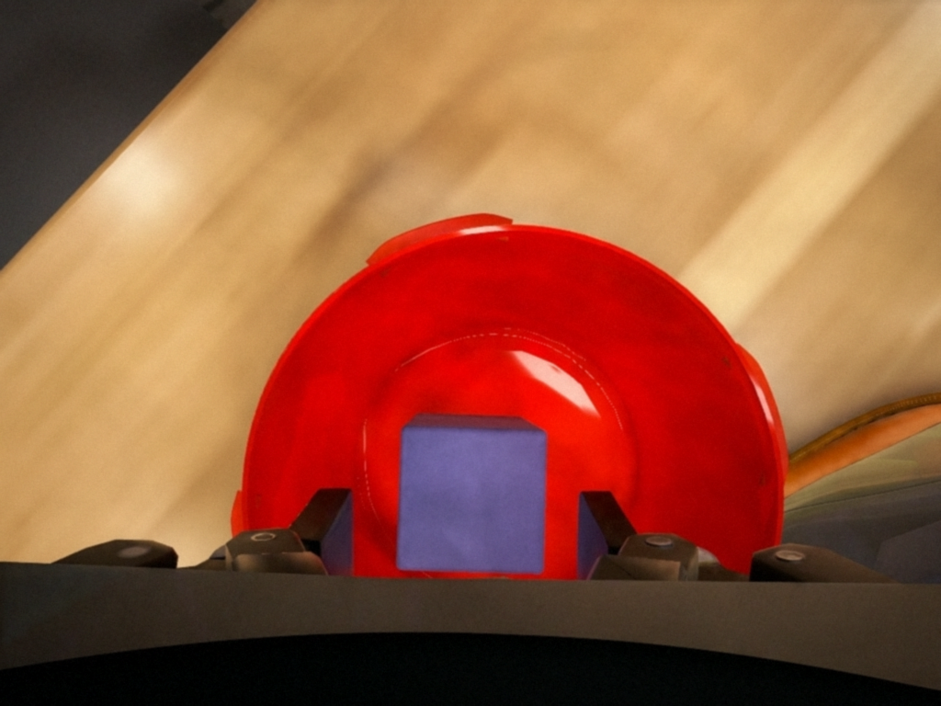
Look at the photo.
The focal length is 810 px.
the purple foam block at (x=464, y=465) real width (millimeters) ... 37
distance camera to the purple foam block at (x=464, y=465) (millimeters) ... 205
